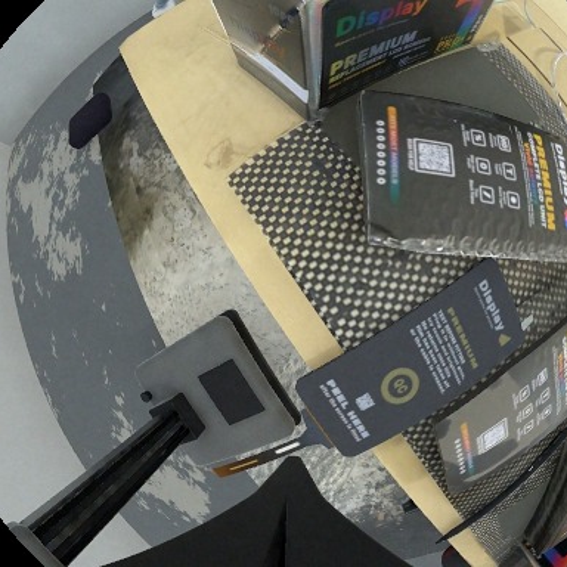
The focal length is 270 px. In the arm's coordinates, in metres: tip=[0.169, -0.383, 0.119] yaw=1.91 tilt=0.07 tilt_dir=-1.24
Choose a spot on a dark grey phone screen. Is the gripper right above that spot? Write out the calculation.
Dark grey phone screen: at (296, 445)
Spot straight below the gripper: (308, 384)
Offset right in the picture: about -0.009 m
Offset up in the picture: about -0.050 m
Picture right, in the arm's axes = (cos(yaw), sin(yaw)) = (cos(1.91), sin(1.91)) = (-0.333, 0.943)
Picture up, in the arm's axes = (-sin(yaw), cos(yaw)) = (-0.943, -0.333)
Move = offset right * picture right + offset up * picture up = -0.009 * (-0.333, 0.943) + (-0.050) * (-0.943, -0.333) = (0.050, 0.008) m
Goal = tip + move = (0.169, -0.383) + (0.050, 0.008) = (0.219, -0.375) m
Distance to move = sqrt(0.050^2 + 0.008^2) = 0.051 m
Lined up (within 0.02 m)? 0.051 >= 0.02, so no
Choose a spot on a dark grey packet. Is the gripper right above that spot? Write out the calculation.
Dark grey packet: at (523, 383)
Spot straight below the gripper: (308, 384)
Offset right in the picture: about 0.158 m
Offset up in the picture: about -0.011 m
Picture right, in the arm's axes = (cos(yaw), sin(yaw)) = (cos(1.91), sin(1.91)) = (-0.333, 0.943)
Picture up, in the arm's axes = (-sin(yaw), cos(yaw)) = (-0.943, -0.333)
Move = offset right * picture right + offset up * picture up = 0.158 * (-0.333, 0.943) + (-0.011) * (-0.943, -0.333) = (-0.042, 0.153) m
Goal = tip + move = (0.169, -0.383) + (-0.042, 0.153) = (0.127, -0.230) m
Distance to move = sqrt((-0.042)^2 + 0.153^2) = 0.159 m
Lined up (within 0.02 m)? 0.159 >= 0.02, so no
